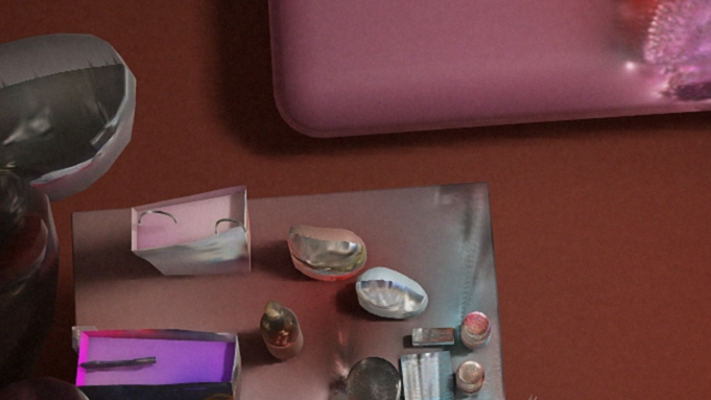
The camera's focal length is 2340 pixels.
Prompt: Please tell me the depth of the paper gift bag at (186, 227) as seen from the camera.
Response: 14.5 feet

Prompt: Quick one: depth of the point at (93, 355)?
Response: 14.5 feet

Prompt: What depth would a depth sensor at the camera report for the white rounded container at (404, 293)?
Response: 14.9 feet

